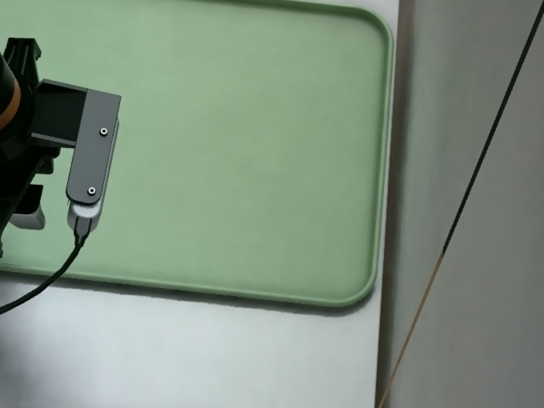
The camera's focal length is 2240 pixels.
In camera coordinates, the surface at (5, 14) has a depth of 6.0ft.
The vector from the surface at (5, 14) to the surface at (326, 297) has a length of 1.2ft.
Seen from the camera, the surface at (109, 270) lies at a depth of 5.7ft.
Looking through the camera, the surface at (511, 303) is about 3.9ft away.
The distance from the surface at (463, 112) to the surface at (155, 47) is 1.4ft.
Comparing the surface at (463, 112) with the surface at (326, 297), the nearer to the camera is the surface at (463, 112).
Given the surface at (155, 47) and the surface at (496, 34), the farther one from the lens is the surface at (155, 47).
